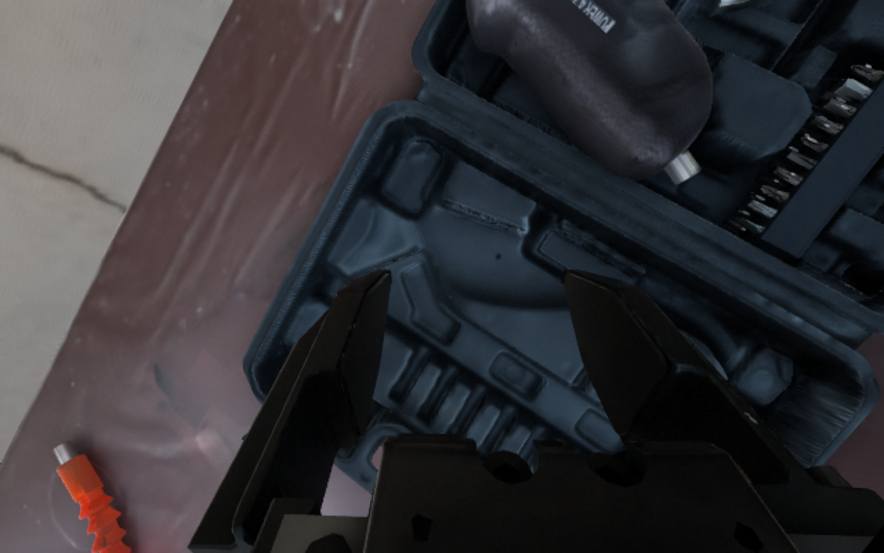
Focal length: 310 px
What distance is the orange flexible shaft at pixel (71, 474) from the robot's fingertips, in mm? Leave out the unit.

341

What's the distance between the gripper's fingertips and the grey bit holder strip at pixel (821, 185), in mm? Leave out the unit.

149

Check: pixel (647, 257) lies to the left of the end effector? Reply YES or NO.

NO

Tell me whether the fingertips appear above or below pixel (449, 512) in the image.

above

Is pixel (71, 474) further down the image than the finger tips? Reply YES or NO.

YES

